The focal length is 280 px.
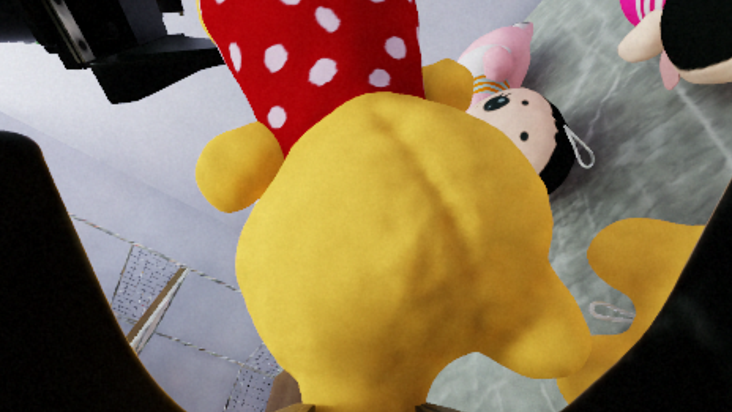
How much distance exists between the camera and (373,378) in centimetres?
7.7

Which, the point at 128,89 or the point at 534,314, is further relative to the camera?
the point at 128,89

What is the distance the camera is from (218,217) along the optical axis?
2.514 feet

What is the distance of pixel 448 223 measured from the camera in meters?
0.070

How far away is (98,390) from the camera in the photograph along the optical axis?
18mm

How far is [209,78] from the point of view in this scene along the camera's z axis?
0.563 metres

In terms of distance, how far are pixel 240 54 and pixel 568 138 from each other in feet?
0.794

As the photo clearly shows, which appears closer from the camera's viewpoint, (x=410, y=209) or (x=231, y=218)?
(x=410, y=209)

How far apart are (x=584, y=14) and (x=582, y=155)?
0.242 metres

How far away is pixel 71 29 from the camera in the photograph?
137 mm

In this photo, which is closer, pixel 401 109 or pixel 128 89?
pixel 401 109

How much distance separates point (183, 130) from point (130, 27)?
20.99 inches

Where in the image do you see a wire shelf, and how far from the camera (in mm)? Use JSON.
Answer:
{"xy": [174, 280], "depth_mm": 366}

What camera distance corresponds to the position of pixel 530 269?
7.9cm

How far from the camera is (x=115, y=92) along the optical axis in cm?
14.8

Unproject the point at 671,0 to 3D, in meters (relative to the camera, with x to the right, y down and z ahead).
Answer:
(0.180, -0.121, 0.166)

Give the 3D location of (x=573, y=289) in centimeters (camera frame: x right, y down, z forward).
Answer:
(14.7, 5.9, 20.5)

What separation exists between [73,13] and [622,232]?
0.310 meters

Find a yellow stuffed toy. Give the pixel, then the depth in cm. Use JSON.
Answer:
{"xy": [357, 313], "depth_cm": 7.0}
